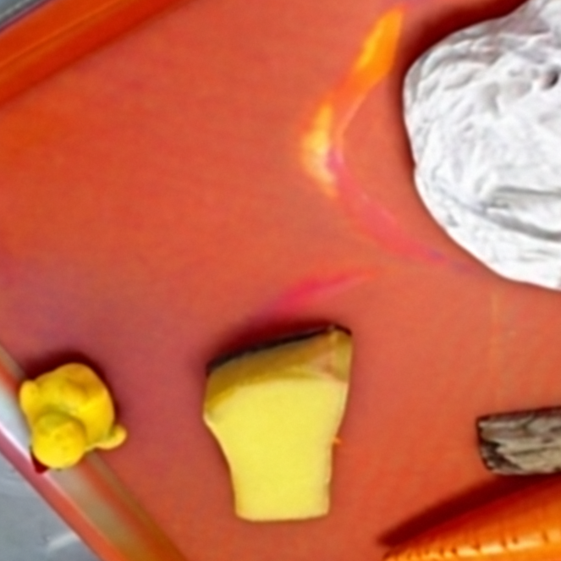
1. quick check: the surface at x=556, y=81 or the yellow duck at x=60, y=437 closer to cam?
surface at x=556, y=81
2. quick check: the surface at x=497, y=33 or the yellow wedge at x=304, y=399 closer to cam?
surface at x=497, y=33
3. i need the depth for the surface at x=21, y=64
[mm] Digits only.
308
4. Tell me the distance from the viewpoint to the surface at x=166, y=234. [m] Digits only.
0.342
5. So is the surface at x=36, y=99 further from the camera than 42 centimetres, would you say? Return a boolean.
false
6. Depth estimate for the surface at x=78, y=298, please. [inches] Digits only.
14.0
